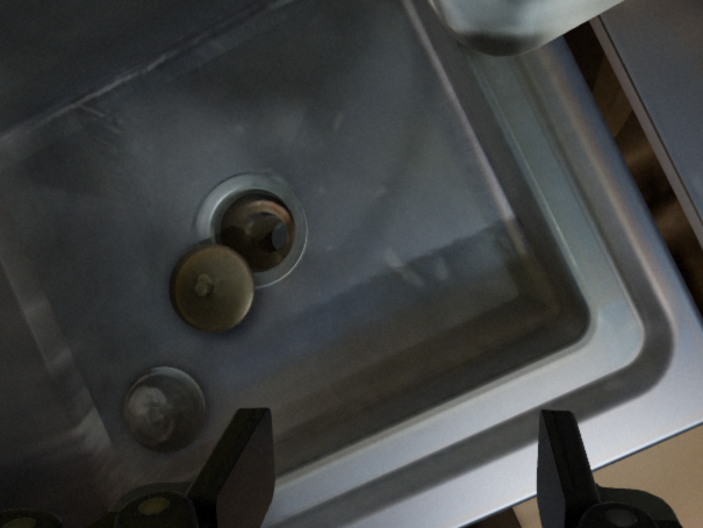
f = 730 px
vertical fingertip jog to the point at (610, 4) in wrist frame ... up 102 millimeters
remaining TCP advance to the point at (610, 4) ... 111 millimeters
the point at (568, 406) depth along approach from the gripper tips ... 268 millimeters
sideways move to the point at (610, 4) ... right 62 millimeters
fingertips to the point at (603, 391) ... 306 millimeters
